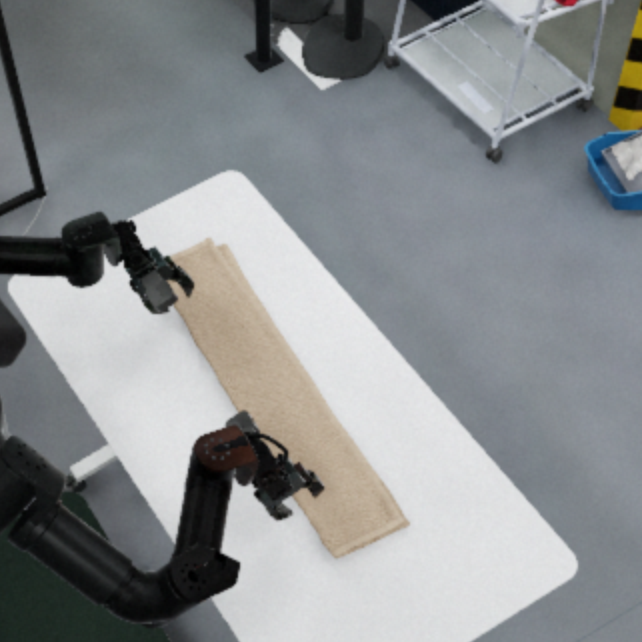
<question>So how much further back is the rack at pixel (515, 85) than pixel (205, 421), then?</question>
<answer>Approximately 1.32 meters</answer>
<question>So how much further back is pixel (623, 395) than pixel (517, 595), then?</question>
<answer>Approximately 1.22 meters</answer>
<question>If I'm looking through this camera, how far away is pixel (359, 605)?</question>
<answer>Approximately 2.19 meters</answer>
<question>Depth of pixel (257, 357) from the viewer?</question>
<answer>Approximately 2.49 meters</answer>
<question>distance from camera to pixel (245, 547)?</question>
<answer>Approximately 2.25 meters</answer>
